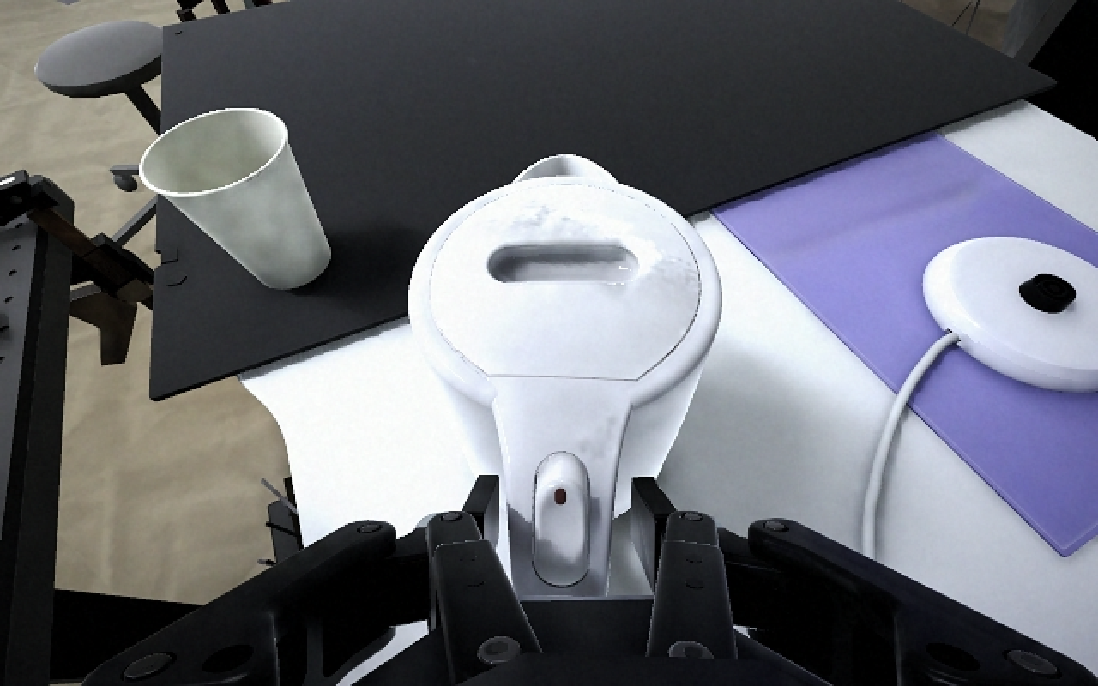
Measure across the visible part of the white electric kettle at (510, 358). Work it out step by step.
Actual size ≈ 11.7 cm
Edge pixels: (410, 315), (678, 432)
Apparent size = √((678 − 410)² + (432 − 315)²) = 292 px
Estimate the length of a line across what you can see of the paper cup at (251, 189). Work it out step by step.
Actual size ≈ 8.4 cm
Edge pixels: (211, 238), (289, 144)
Apparent size = √((289 − 211)² + (238 − 144)²) = 122 px
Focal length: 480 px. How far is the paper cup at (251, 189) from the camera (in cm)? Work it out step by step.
Distance = focal length × actual size ÷ apparent size = 480 × 8.4 ÷ 122 = 33.0 cm
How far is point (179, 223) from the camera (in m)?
0.428
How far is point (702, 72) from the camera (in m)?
0.530
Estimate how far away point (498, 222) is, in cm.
19.8
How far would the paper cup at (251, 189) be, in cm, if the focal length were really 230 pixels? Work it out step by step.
Distance = focal length × actual size ÷ apparent size = 230 × 8.4 ÷ 122 = 15.8 cm
